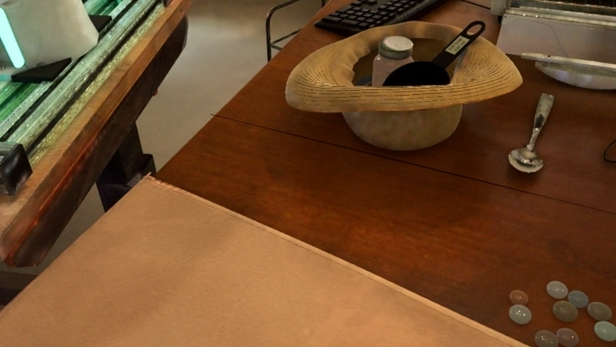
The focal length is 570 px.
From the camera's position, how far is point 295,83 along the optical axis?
680 mm

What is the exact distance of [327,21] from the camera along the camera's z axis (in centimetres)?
100.5

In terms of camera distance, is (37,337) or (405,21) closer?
(37,337)

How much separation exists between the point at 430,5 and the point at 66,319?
80.4 centimetres

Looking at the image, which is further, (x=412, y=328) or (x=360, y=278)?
(x=360, y=278)

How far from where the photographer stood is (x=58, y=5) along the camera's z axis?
26.38 inches

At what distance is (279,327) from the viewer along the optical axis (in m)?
0.524

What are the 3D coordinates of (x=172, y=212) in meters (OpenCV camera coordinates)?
(-0.154, 0.044, 0.646)

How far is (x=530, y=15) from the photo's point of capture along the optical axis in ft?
3.134

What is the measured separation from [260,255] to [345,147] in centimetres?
21.0

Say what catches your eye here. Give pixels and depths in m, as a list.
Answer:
- black measuring cup [424,72]: 0.720 m
- spoon [532,163]: 0.699 m
- glass pebble [560,309]: 0.523 m

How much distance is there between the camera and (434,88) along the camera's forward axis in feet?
1.934

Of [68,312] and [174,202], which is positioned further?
[174,202]

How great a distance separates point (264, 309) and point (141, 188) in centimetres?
23.9

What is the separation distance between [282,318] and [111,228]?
0.750ft

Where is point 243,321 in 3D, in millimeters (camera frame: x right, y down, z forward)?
(-60, 137, 530)

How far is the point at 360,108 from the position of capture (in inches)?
23.60

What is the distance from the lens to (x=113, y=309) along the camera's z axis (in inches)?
21.34
